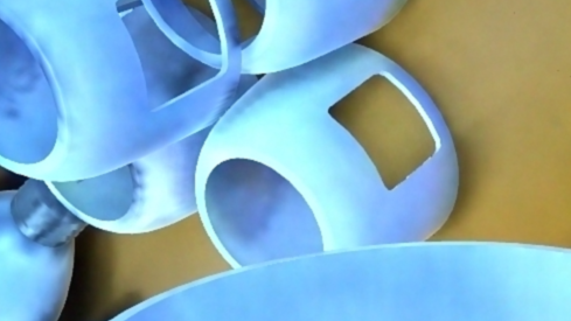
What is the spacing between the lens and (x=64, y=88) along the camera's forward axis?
0.809ft

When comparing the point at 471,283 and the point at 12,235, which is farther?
the point at 12,235

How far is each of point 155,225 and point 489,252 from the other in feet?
0.68

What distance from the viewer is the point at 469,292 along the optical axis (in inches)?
5.76

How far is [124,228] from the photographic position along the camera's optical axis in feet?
1.12

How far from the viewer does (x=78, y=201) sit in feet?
1.18

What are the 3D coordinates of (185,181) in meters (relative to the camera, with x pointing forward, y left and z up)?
(0.330, 0.029, -0.006)

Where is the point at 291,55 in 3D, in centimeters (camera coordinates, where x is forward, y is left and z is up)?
(27.5, -0.2, 2.5)

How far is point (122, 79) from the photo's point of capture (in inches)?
9.89

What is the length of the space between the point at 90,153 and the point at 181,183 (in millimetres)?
73

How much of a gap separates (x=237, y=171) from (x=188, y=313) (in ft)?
0.65

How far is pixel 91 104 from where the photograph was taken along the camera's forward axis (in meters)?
0.25

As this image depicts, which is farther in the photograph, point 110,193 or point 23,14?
point 110,193

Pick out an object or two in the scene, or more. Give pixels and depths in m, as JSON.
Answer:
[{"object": "white housing", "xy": [62, 35], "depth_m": 0.245}]

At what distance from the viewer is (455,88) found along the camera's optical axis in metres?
0.30

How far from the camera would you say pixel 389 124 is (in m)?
0.32

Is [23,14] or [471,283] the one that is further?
[23,14]

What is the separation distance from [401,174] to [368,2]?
0.07m
